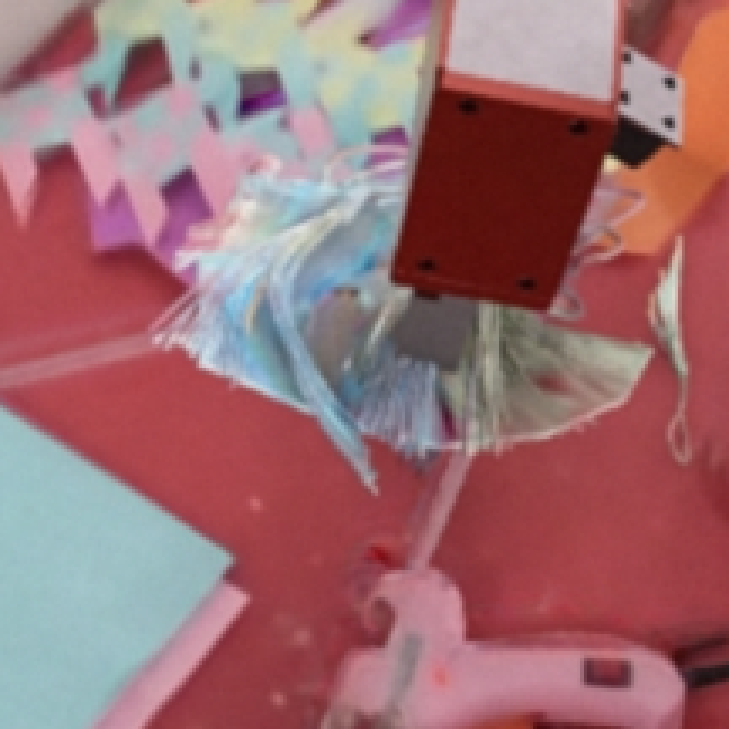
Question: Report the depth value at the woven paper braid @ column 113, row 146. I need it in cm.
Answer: Relative to the camera, the woven paper braid @ column 113, row 146 sits at a depth of 77.1 cm.

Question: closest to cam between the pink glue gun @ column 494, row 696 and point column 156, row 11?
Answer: Comparing the pink glue gun @ column 494, row 696 and point column 156, row 11, the smaller distance from the camera belongs to the pink glue gun @ column 494, row 696.

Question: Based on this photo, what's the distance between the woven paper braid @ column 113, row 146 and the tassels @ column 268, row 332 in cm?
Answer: Measured in 3D, the distance from the woven paper braid @ column 113, row 146 to the tassels @ column 268, row 332 is 21.3 cm.

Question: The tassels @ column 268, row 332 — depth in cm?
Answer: The range from the camera to the tassels @ column 268, row 332 is 58.8 cm.

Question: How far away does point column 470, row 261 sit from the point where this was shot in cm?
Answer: Point column 470, row 261 appears at a camera distance of 45.3 cm.

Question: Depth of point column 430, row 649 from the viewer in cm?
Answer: The range from the camera to point column 430, row 649 is 60.5 cm.

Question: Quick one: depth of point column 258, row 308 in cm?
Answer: From where the picture was taken, point column 258, row 308 is about 59.3 cm away.

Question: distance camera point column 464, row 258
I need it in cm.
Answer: The distance between the lens and point column 464, row 258 is 45.3 cm.

